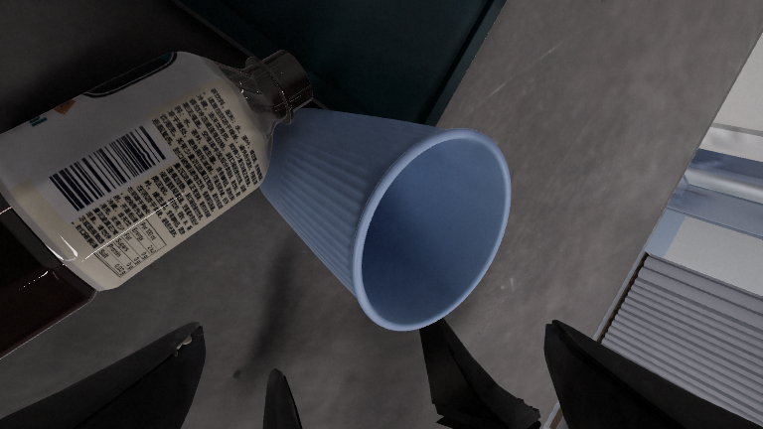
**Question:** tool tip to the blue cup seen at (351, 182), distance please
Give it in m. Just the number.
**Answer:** 0.067

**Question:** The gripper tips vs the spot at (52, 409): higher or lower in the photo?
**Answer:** higher

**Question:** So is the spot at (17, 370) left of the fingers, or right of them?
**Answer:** left

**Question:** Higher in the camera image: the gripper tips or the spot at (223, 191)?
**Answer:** the spot at (223, 191)

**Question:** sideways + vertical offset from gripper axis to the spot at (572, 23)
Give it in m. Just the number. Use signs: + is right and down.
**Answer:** [0.151, -0.091]

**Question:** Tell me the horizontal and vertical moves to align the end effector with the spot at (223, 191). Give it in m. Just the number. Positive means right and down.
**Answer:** [-0.058, -0.023]

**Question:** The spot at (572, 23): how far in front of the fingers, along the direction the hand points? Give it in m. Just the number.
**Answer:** 0.293

